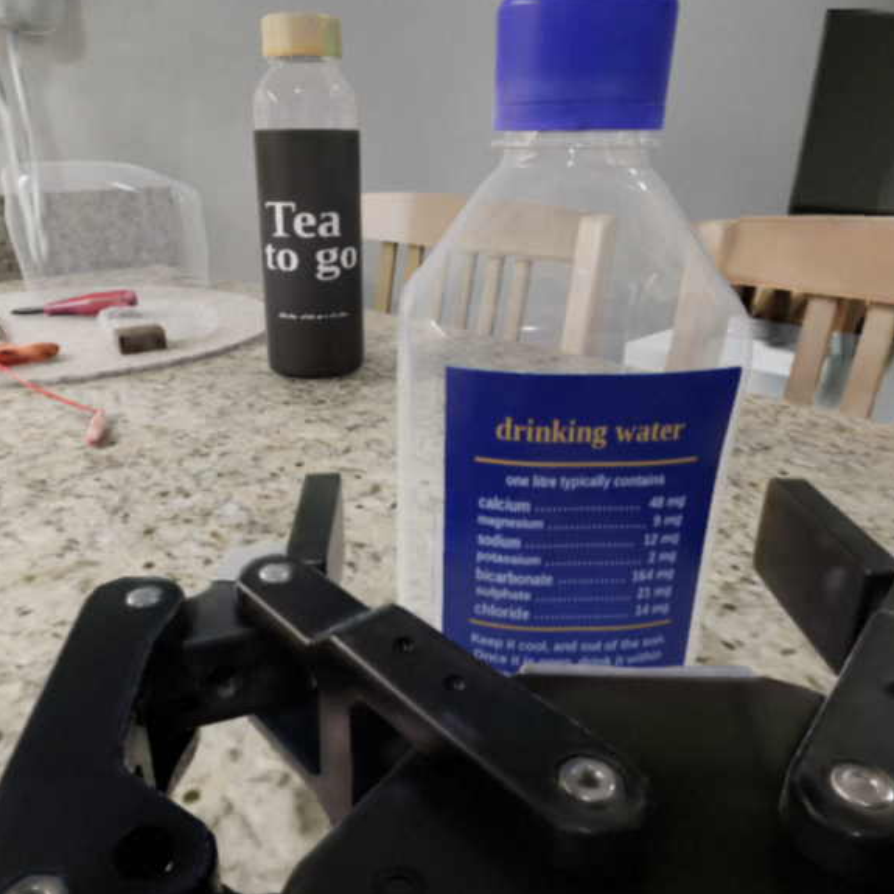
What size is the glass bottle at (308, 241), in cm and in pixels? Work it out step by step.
Physical size: about 20.5 cm
Edge pixels: (304, 54), (311, 379)
Size in pixels = sqrt((311 - 304)^2 + (379 - 54)^2) = 325 px
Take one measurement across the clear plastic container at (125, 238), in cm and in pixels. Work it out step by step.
Physical size: about 19.7 cm
Edge pixels: (8, 230), (206, 230)
Size in pixels = 206 - 8 = 198 px
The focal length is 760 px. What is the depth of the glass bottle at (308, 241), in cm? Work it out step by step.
Depth = focal length * physical size / size in pixels = 760 * 20.5 / 325 = 47.9 cm
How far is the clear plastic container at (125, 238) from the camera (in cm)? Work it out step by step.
Depth = focal length * physical size / size in pixels = 760 * 19.7 / 198 = 75.6 cm
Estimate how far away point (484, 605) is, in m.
0.138
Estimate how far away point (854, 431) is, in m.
0.440
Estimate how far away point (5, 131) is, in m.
0.866
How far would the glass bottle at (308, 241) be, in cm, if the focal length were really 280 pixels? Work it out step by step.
Depth = focal length * physical size / size in pixels = 280 * 20.5 / 325 = 17.7 cm
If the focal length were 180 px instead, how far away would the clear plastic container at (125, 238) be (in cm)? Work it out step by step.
Depth = focal length * physical size / size in pixels = 180 * 19.7 / 198 = 17.9 cm
